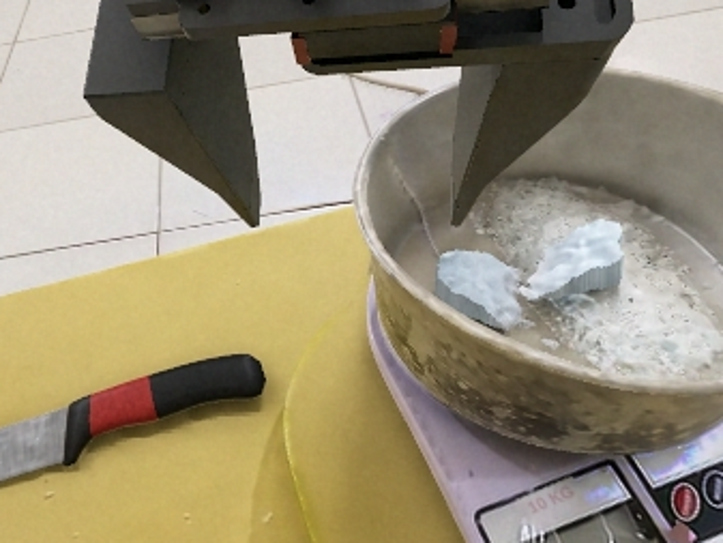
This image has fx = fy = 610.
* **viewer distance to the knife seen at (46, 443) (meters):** 0.310
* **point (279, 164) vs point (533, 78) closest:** point (533, 78)
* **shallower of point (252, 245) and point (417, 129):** point (417, 129)
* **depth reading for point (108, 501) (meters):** 0.296
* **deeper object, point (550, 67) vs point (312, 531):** point (312, 531)
